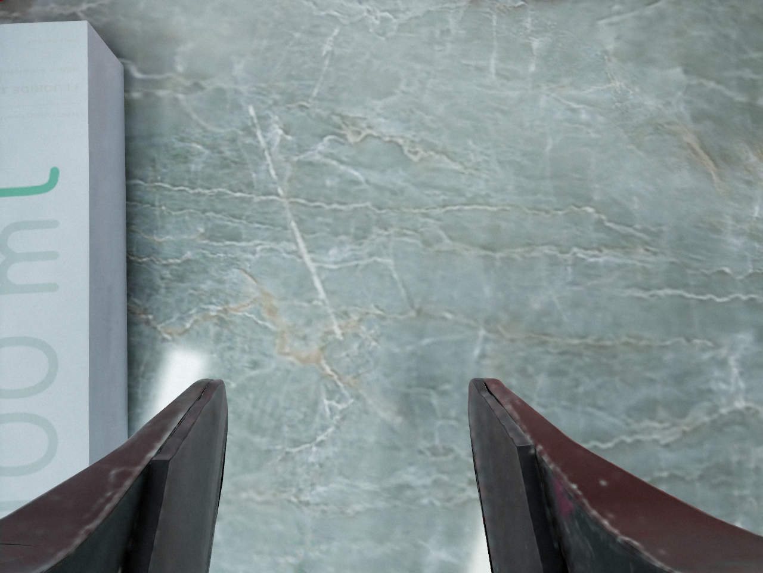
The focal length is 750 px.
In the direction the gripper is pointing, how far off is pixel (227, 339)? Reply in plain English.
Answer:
0.082 metres more.
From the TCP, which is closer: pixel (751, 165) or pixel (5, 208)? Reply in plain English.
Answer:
Pixel (5, 208).
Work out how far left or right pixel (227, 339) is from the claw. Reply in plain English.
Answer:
Best guess: 0.045 metres to the left.
